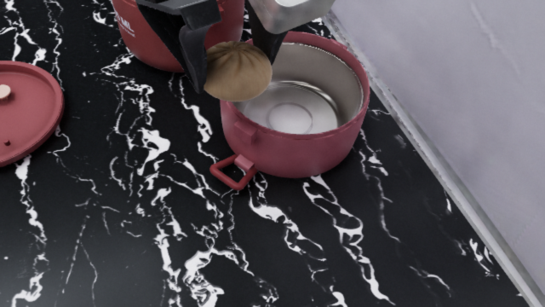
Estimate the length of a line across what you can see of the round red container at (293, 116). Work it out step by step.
Actual size ≈ 18.7 cm
Opposite edges: (226, 184), (355, 56)
Size in the image = sqrt((355 - 226)^2 + (184 - 56)^2) = 182 px
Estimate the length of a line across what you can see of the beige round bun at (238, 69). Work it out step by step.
Actual size ≈ 5.0 cm
Opposite edges: (236, 101), (240, 41)
Size in the image = sqrt((240 - 236)^2 + (101 - 41)^2) = 60 px
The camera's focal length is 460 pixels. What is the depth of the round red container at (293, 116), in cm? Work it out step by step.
Depth = focal length * actual size / size in the image = 460 * 18.7 / 182 = 47.3 cm
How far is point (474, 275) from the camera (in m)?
0.401
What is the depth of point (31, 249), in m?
0.387
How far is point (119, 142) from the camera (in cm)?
46.1
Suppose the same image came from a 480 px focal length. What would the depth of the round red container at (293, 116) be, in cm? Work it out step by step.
Depth = focal length * actual size / size in the image = 480 * 18.7 / 182 = 49.3 cm
